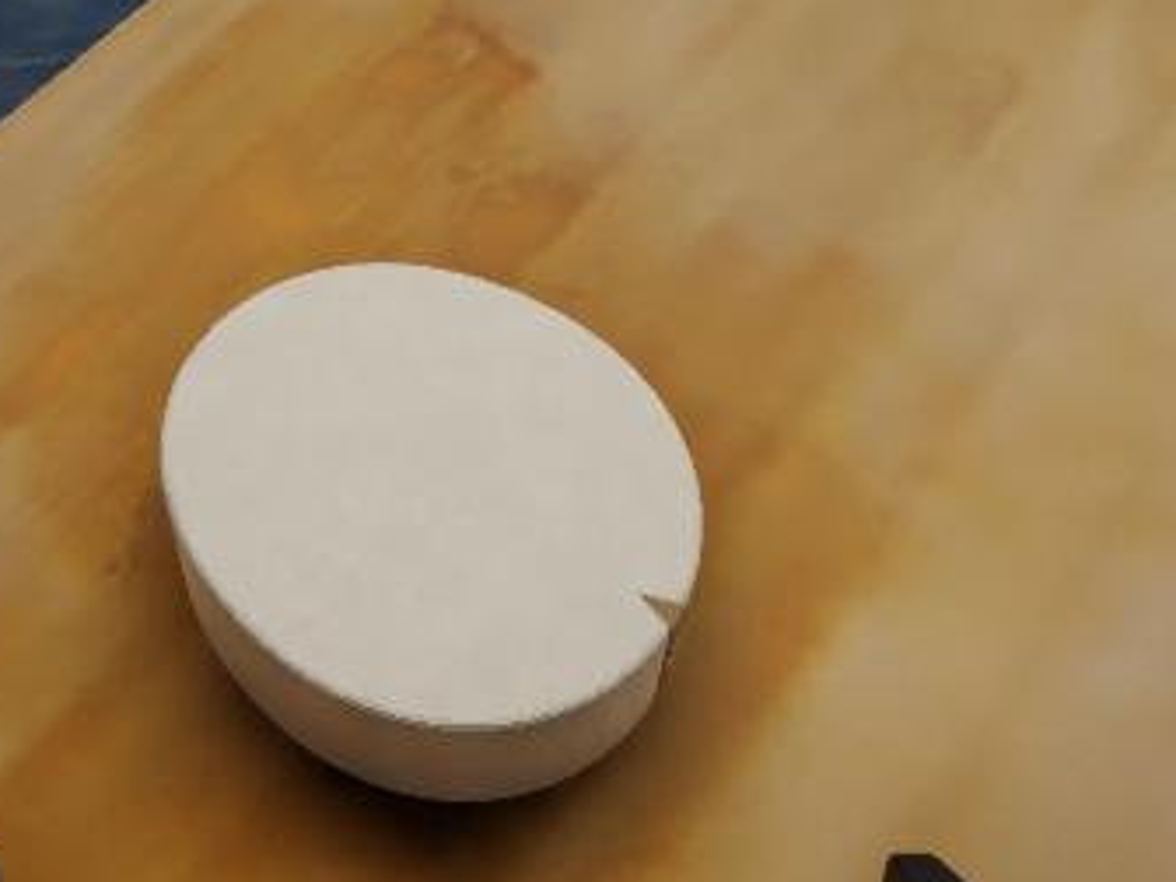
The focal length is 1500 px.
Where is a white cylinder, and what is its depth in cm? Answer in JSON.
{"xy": [484, 537], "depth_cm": 16.8}
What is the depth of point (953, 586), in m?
0.19
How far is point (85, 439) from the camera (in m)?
0.20
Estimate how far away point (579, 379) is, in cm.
18.0
